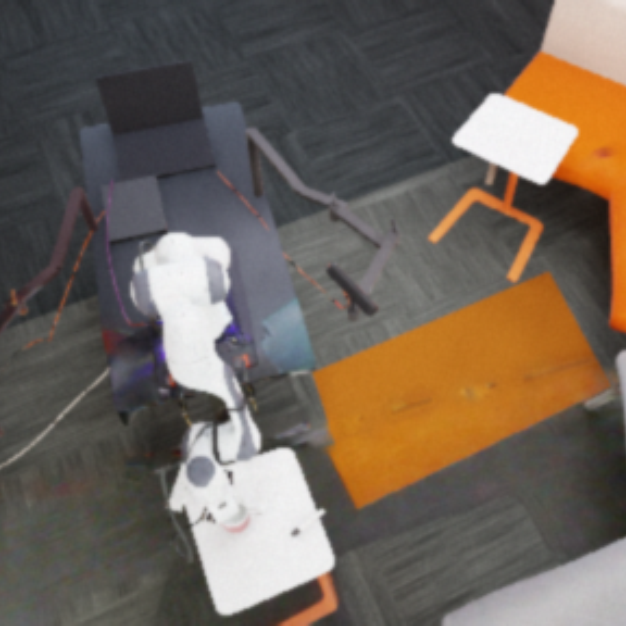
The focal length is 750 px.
**Depth reading at the laptop at pixel <155, 135>, in meters? Just the number.**
2.80

**What is the width of the laptop at pixel <155, 135>, in meters? Just the number.**
0.34

